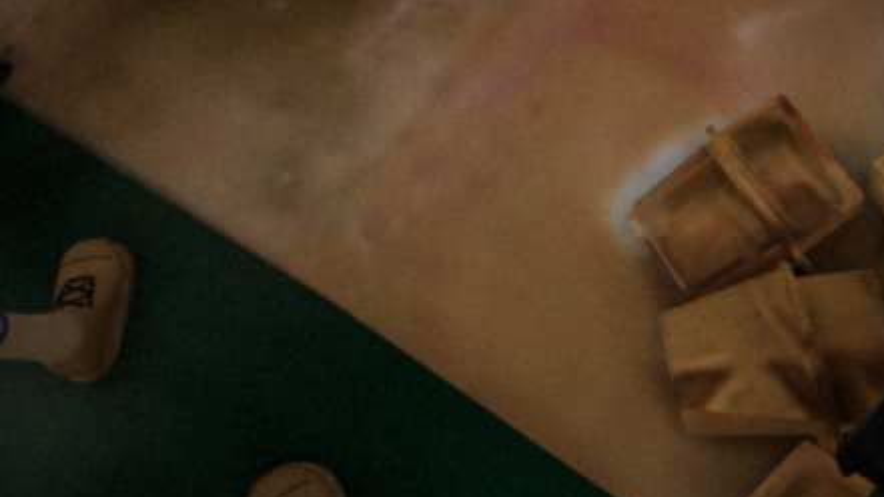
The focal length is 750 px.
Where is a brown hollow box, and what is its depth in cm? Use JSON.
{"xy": [746, 173], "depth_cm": 31.8}
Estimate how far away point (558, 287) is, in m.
0.344
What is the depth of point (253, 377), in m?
0.360
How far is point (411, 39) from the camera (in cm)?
41.7
